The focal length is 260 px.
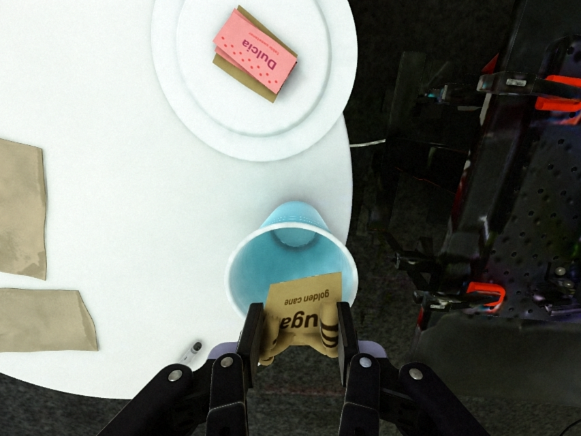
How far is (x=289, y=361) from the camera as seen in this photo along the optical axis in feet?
4.296

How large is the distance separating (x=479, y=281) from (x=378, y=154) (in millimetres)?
729

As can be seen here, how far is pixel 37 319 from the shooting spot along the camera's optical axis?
0.354 m

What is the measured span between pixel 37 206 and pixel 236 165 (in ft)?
0.724

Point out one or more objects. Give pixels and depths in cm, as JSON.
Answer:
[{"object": "brown sugar packet", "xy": [229, 70], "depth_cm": 23.7}, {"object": "pink packet", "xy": [269, 63], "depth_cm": 22.1}, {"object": "brown napkin", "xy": [5, 322], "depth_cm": 36.0}]

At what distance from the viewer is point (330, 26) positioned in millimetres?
231

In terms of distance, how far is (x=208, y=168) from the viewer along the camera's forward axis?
0.936ft

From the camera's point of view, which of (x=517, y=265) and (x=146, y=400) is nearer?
(x=146, y=400)

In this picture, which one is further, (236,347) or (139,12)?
(139,12)

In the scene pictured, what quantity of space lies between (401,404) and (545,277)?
1.085ft

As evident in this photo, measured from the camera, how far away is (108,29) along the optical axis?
247mm

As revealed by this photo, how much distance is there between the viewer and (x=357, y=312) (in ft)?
3.922

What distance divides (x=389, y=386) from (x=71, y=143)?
13.73 inches

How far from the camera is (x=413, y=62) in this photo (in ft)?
2.481

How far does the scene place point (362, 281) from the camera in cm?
114.0

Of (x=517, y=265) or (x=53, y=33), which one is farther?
(x=517, y=265)

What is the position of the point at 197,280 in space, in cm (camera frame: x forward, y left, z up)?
(33.3, 11.3, -7.7)

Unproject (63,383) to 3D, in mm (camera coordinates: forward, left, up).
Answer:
(401, 324, -238)
